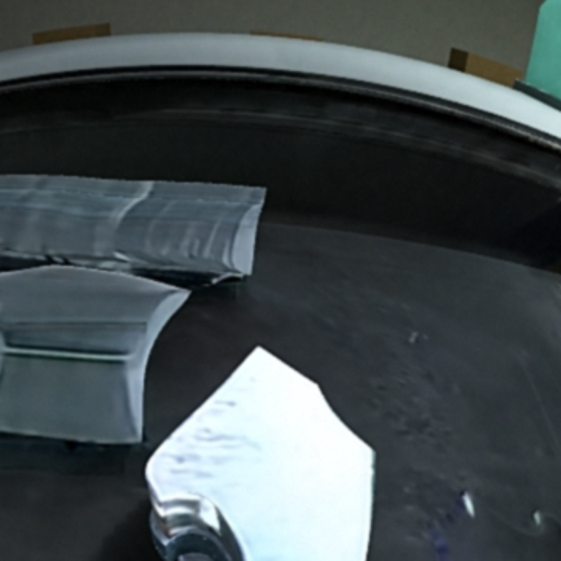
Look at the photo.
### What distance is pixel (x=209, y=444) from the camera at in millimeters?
roughly 194 millimeters

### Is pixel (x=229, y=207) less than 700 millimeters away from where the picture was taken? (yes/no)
yes

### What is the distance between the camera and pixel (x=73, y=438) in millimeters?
roughly 247 millimeters

